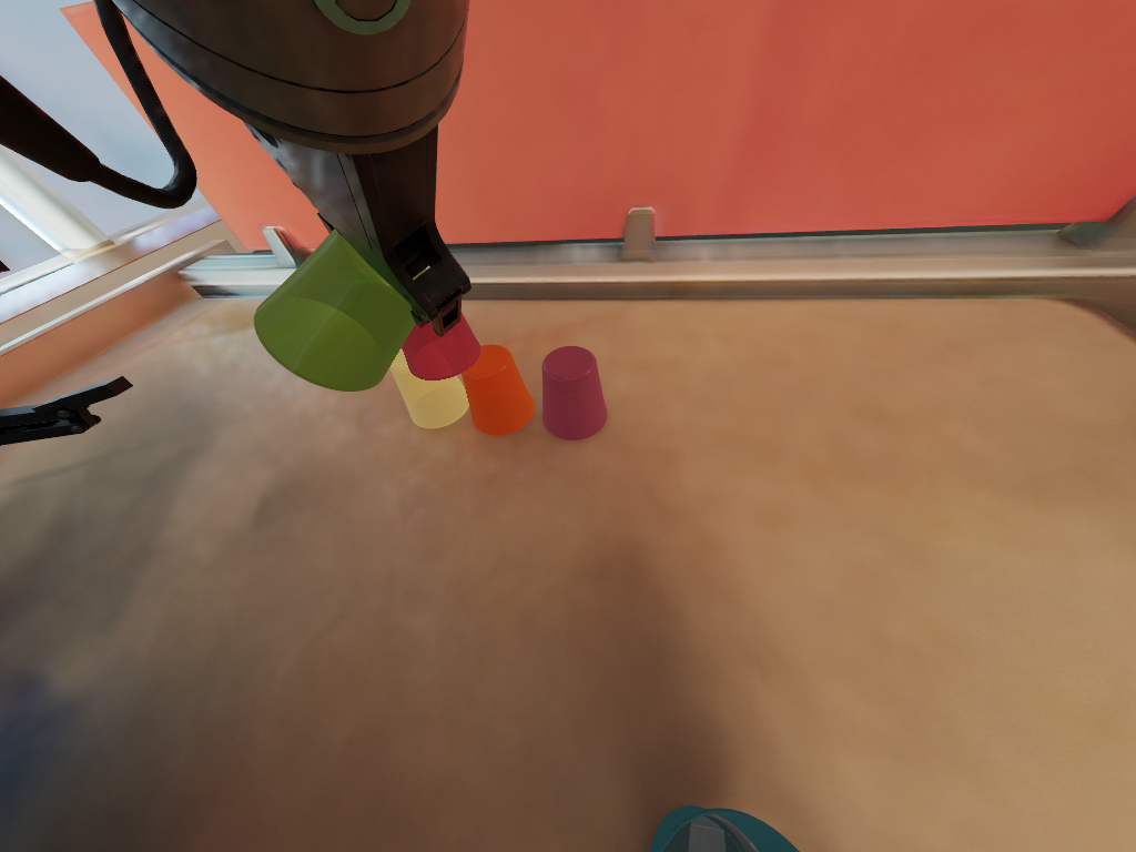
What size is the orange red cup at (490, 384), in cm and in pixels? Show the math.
Real size ≈ 9.0 cm
Edges: (478, 358), (512, 432)
Apparent size = √((512 − 478)² + (432 − 358)²) = 81 px
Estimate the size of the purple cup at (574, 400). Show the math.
Real size ≈ 10.0 cm
Edges: (573, 346), (575, 440)
Apparent size = √((575 − 573)² + (440 − 346)²) = 94 px
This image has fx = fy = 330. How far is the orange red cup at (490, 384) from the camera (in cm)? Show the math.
Depth = focal length × real size ÷ apparent size = 330 × 9.0 ÷ 81 = 36.7 cm
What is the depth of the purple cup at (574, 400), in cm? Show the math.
Depth = focal length × real size ÷ apparent size = 330 × 10.0 ÷ 94 = 35.1 cm
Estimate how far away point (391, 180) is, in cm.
8.7
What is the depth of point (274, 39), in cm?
4.4
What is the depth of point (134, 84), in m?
0.076
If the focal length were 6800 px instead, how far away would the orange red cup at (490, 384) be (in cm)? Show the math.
Depth = focal length × real size ÷ apparent size = 6800 × 9.0 ÷ 81 = 755.6 cm
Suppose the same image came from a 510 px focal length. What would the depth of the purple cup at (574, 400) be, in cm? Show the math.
Depth = focal length × real size ÷ apparent size = 510 × 10.0 ÷ 94 = 54.3 cm
